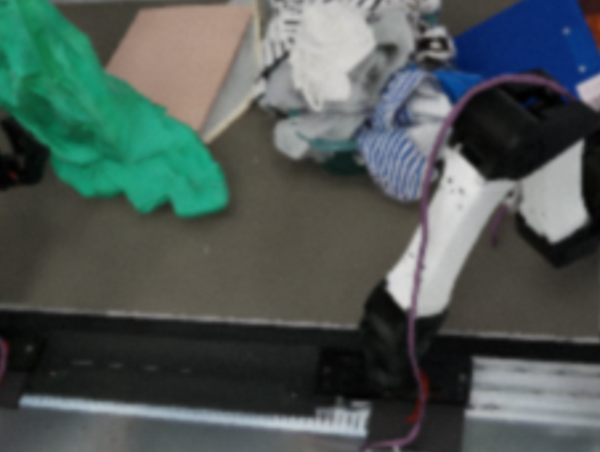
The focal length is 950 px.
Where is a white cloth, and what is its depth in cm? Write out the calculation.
Position in the image: (325, 81)
Endpoints: (305, 95), (352, 4)
Size in pixels = √((352 − 305)² + (95 − 4)²) = 102 px
Physical size ≈ 15.6 cm
Depth = focal length × physical size ÷ size in pixels = 950 × 15.6 ÷ 102 = 145.3 cm
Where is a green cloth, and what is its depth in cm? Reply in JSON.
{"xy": [78, 102], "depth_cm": 141.3}
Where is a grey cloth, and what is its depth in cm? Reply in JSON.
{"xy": [280, 89], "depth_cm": 144.5}
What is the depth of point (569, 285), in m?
1.265
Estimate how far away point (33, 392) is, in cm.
136.0
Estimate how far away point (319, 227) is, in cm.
141.6
